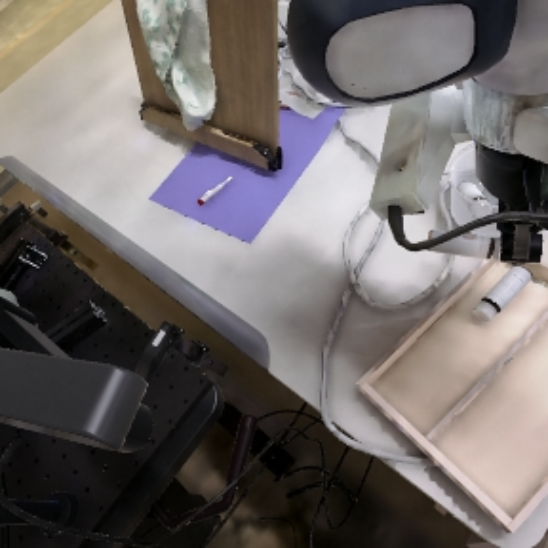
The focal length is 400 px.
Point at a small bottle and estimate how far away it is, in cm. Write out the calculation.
Position in the image: (497, 303)
Edge pixels: (477, 317), (527, 268)
Span in pixels = sqrt((527 - 477)^2 + (317 - 268)^2) = 70 px
True span: about 8.1 cm
Distance from the camera = focal length * true span / span in pixels = 400 * 8.1 / 70 = 46.3 cm
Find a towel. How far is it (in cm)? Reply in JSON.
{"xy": [174, 25], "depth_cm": 64.9}
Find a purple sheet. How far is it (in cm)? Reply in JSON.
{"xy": [221, 210], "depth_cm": 69.2}
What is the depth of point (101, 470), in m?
0.480
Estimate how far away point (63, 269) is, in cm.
69.3
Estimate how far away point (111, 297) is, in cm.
62.3
